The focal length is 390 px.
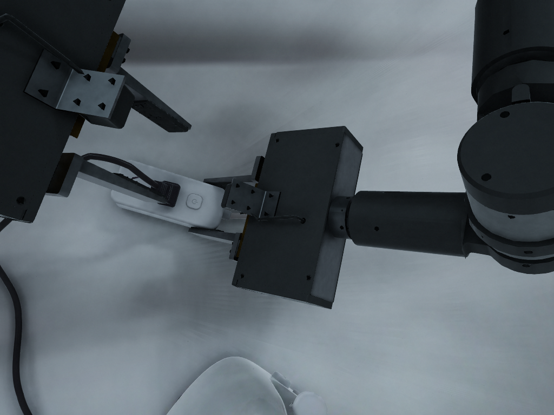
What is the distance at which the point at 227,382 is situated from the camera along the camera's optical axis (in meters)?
0.339

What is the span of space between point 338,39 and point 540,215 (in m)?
0.434

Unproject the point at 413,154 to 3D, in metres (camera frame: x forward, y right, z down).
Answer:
(0.549, 0.192, -0.075)

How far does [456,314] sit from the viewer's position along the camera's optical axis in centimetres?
52.2

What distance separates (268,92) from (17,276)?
1.151ft

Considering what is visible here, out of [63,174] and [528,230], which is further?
[63,174]

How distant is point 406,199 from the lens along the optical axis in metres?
0.292

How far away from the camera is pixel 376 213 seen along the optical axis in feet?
0.978

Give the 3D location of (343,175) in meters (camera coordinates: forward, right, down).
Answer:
(0.346, 0.059, -0.029)

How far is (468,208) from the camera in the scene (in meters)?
0.242

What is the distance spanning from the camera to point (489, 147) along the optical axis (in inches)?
7.96

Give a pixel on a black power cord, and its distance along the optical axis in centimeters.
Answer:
(19, 394), 36.5 centimeters

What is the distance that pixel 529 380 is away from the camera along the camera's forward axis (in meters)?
0.535

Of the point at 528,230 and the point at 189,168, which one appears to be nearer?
the point at 528,230

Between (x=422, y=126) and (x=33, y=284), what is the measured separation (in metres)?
0.524

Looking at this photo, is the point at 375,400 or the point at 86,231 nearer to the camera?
the point at 86,231

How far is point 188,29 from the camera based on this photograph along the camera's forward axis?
491 mm

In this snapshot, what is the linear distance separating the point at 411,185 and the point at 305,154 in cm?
24.2
